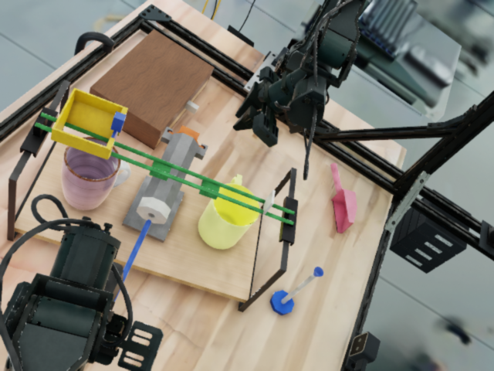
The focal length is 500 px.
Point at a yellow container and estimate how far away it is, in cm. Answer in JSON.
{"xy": [94, 124], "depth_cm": 72.4}
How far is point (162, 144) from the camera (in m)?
1.02
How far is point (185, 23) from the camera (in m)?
1.26
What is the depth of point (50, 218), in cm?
80.0
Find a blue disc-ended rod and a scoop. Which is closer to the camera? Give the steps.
Blue disc-ended rod: at (283, 304), depth ≈ 91.5 cm
Scoop: at (346, 217), depth ≈ 109.4 cm
Compare the depths: 91.5 < 109.4
Closer: blue disc-ended rod
